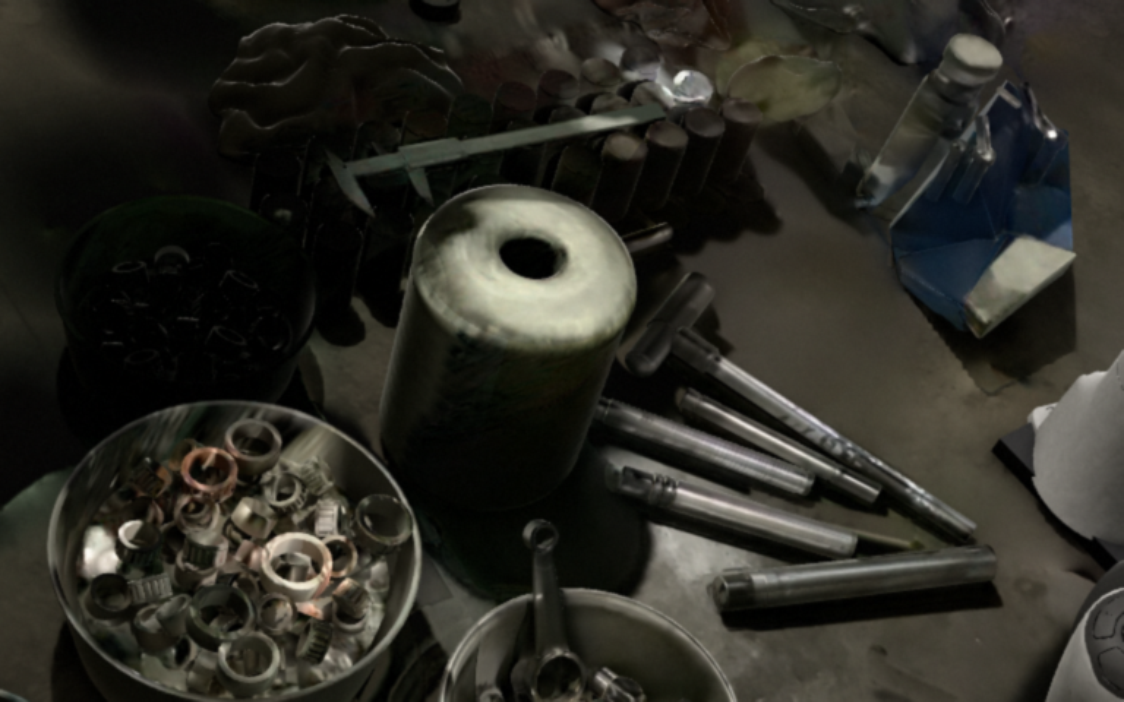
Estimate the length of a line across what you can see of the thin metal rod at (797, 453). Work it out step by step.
True span ≈ 19.1 cm
Edge pixels: (683, 396), (878, 495)
Span in the image = √((878 − 683)² + (495 − 396)²) = 219 px
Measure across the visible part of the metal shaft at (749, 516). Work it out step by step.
True span ≈ 20.7 cm
Edge pixels: (619, 477), (854, 548)
Span in the image = √((854 − 619)² + (548 − 477)²) = 245 px
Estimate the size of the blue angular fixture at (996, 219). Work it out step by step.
True span ≈ 20.9 cm
Edge pixels: (924, 304), (1068, 136)
Span in the image = √((1068 − 924)² + (304 − 136)²) = 221 px
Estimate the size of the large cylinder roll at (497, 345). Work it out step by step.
True span ≈ 26.6 cm
Edge pixels: (440, 499), (555, 193)
Span in the image = √((555 − 440)² + (499 − 193)²) = 327 px
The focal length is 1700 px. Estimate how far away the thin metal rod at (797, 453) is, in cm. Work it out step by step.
Distance from the camera = focal length × true span / span in the image = 1700 × 19.1 / 219 = 148.3 cm
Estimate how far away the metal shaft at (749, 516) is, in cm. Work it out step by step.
Distance from the camera = focal length × true span / span in the image = 1700 × 20.7 / 245 = 143.6 cm
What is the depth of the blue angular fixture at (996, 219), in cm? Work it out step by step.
Distance from the camera = focal length × true span / span in the image = 1700 × 20.9 / 221 = 160.8 cm
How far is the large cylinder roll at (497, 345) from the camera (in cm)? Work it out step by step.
Distance from the camera = focal length × true span / span in the image = 1700 × 26.6 / 327 = 138.3 cm
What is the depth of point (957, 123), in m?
1.67
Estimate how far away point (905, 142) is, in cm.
170.5
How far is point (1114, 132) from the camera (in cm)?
196.7
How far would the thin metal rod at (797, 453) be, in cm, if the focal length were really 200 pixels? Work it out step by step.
Distance from the camera = focal length × true span / span in the image = 200 × 19.1 / 219 = 17.4 cm
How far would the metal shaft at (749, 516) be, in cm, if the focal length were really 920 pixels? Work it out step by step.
Distance from the camera = focal length × true span / span in the image = 920 × 20.7 / 245 = 77.7 cm
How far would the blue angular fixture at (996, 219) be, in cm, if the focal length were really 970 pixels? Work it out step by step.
Distance from the camera = focal length × true span / span in the image = 970 × 20.9 / 221 = 91.7 cm
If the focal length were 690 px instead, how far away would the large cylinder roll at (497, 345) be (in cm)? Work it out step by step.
Distance from the camera = focal length × true span / span in the image = 690 × 26.6 / 327 = 56.1 cm
